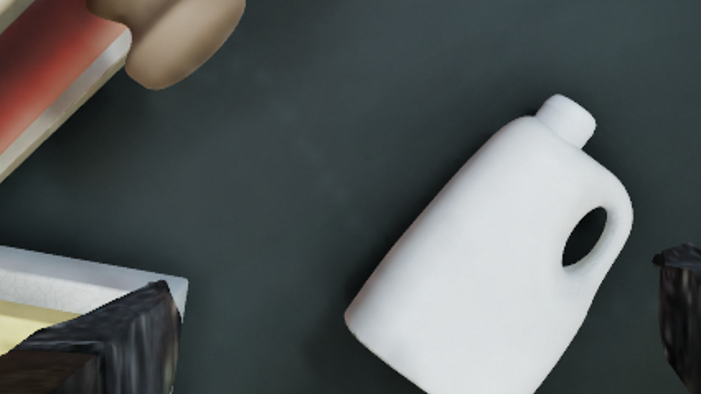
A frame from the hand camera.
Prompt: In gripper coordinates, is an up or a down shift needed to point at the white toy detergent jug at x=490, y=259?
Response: For pointing at the white toy detergent jug at x=490, y=259, the required vertical shift in the end effector's frame is down.

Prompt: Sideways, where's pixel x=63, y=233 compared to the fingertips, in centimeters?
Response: 7.6 centimeters to the left, approximately.

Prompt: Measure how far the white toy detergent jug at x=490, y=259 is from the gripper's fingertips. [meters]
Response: The white toy detergent jug at x=490, y=259 is 0.075 meters away.

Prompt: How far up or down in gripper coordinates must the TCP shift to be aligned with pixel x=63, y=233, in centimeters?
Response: In the gripper's own frame, the vertical correction needed to align with pixel x=63, y=233 is 5.0 centimeters down.

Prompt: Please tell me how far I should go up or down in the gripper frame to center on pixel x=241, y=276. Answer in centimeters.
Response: The up/down offset of pixel x=241, y=276 from the tool axis, in the gripper's own frame, is 5.8 centimeters down.

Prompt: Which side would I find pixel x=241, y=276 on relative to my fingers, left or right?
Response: Pixel x=241, y=276? left.

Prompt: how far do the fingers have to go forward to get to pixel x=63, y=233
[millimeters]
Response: Estimated 89 millimeters.

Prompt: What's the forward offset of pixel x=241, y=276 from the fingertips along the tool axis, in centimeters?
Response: 8.4 centimeters forward.

